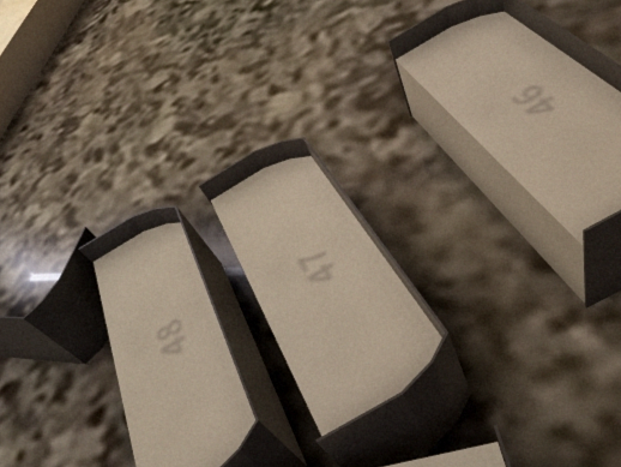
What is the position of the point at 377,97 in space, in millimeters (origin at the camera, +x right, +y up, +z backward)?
(18, 36, -172)

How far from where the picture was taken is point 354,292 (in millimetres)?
113

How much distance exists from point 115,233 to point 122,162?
0.205ft

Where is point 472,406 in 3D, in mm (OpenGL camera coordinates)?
(29, -31, -112)

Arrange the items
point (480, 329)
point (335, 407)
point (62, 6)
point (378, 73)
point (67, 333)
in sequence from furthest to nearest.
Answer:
point (62, 6) > point (378, 73) > point (67, 333) > point (480, 329) > point (335, 407)

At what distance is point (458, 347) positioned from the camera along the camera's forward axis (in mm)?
120

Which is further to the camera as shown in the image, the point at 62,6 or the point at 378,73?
the point at 62,6

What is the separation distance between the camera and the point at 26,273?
7.11 inches

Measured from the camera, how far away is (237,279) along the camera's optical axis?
0.150 meters

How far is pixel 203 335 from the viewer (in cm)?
11.9

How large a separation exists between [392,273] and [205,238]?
66 millimetres

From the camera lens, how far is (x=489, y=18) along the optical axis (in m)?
0.146

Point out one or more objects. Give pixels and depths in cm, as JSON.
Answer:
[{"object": "thin dark bent strip", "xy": [61, 317], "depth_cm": 13.9}, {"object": "pale grey block", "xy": [377, 397], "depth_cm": 9.9}]

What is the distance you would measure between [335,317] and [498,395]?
32 millimetres

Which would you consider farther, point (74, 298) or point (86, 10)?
point (86, 10)

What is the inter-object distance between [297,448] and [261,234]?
44 mm

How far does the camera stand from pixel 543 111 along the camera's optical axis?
0.124 meters

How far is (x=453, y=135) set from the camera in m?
0.137
